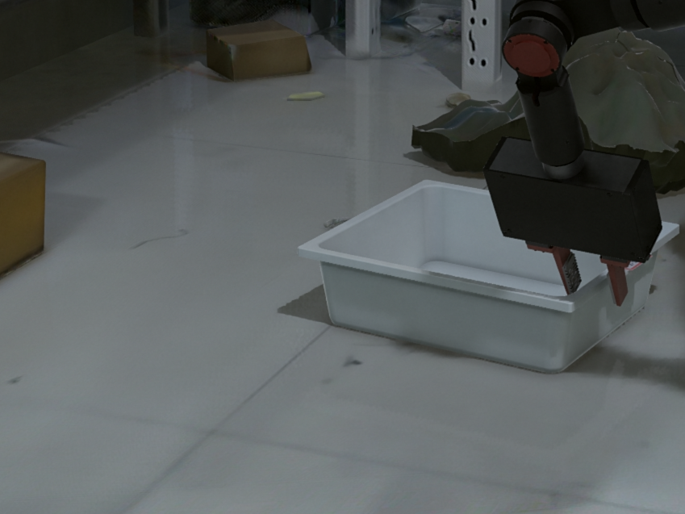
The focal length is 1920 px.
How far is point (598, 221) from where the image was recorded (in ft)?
5.435

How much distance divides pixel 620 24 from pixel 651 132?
65.5 centimetres

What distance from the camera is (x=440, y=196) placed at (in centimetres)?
204.3

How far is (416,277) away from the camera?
70.59 inches

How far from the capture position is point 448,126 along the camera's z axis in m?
2.379

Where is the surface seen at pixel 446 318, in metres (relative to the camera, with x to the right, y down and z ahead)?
(0.098, 0.058, 1.807)

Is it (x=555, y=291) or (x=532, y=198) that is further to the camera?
(x=555, y=291)

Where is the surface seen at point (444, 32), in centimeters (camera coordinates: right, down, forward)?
(16.1, -35.6, 304.2)

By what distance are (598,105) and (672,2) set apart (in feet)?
2.330

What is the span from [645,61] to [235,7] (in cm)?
99.5

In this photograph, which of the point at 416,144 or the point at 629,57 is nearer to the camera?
the point at 629,57

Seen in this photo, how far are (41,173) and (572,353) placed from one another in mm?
625

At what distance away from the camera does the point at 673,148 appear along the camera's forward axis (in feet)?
7.142

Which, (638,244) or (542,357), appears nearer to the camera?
(638,244)

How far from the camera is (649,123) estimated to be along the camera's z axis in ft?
7.105

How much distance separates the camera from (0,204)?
6.499ft

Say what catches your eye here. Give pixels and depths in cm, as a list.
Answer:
- small brown carton (240, 56): 275.7 cm

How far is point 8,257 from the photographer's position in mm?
2021
